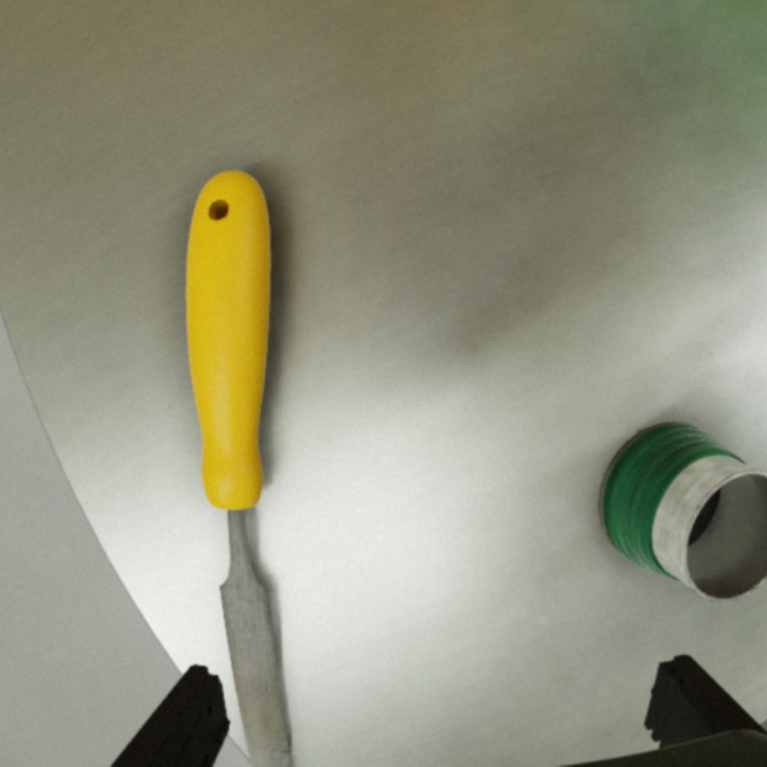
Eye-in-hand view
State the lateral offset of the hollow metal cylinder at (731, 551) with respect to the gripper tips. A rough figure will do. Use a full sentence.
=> In the left-right direction, the hollow metal cylinder at (731, 551) is displaced from the claw by 0.11 meters right.
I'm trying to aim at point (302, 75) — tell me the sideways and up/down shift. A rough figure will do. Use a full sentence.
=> Centering the claw on point (302, 75) means moving it 0.05 meters left and 0.17 meters up.
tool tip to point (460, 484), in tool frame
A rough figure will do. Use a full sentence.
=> Using the gripper's own axes, the move from the fingertips to point (460, 484) is 0.01 meters right, 0.02 meters up and 0.10 meters forward.
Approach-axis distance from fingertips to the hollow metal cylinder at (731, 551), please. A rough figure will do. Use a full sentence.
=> The forward offset of the hollow metal cylinder at (731, 551) from the gripper's fingertips along the tool axis is 0.07 meters.
